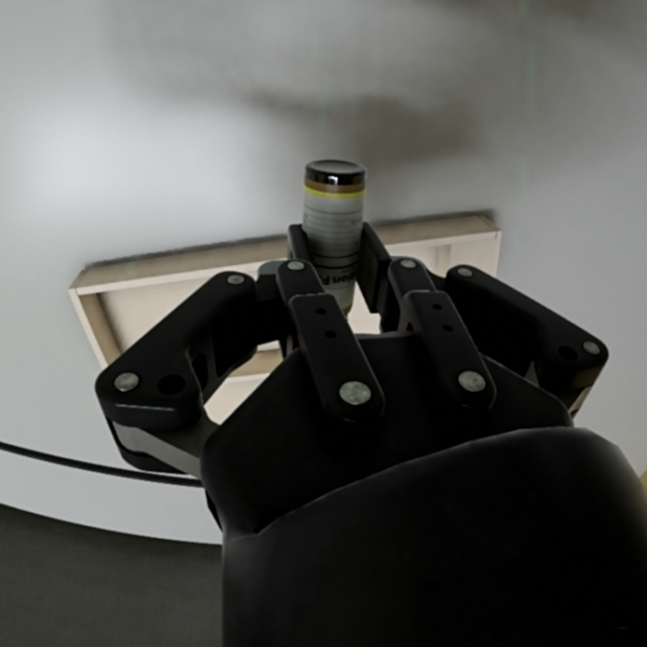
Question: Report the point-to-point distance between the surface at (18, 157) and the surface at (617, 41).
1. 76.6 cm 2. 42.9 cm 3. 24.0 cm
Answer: 2

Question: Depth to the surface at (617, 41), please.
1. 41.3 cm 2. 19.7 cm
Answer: 2

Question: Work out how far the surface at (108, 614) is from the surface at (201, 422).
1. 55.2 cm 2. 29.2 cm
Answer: 1

